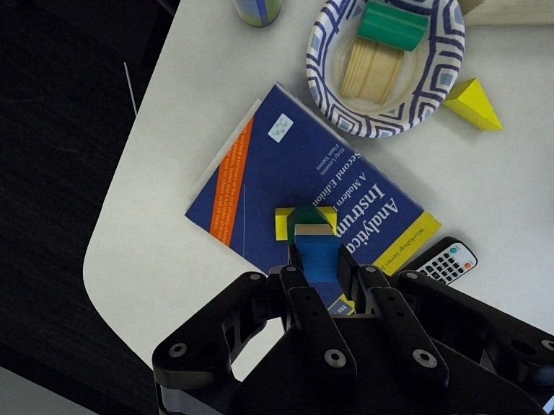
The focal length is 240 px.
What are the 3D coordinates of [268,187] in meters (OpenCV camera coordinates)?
(-0.009, -0.022, 0.263)

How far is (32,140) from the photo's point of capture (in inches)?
43.23

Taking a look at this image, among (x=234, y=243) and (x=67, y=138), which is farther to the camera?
(x=67, y=138)

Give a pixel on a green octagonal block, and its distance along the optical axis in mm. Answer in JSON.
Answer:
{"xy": [301, 212], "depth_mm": 211}

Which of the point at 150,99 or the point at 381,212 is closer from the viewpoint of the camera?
the point at 381,212

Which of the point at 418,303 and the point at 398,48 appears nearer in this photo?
the point at 418,303

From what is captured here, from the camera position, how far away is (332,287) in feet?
0.958

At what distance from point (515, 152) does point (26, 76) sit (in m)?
1.629

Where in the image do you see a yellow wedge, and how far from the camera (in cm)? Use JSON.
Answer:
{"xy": [471, 101], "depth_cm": 24.4}

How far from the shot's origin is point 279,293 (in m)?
0.114

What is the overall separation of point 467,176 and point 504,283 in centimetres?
17.4

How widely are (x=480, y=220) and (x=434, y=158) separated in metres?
0.109

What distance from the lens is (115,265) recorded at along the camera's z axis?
0.365 metres

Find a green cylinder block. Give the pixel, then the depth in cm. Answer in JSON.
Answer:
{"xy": [399, 25], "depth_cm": 22.3}

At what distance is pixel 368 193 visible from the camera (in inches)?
10.33

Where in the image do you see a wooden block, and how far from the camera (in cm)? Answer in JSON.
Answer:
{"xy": [381, 73], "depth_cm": 25.4}

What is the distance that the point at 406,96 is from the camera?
0.264 metres

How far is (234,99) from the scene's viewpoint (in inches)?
11.21

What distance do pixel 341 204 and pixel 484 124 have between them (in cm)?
18.1

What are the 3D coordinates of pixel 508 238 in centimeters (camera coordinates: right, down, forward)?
(31.1, 4.2, 31.6)

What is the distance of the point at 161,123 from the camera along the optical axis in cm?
29.8
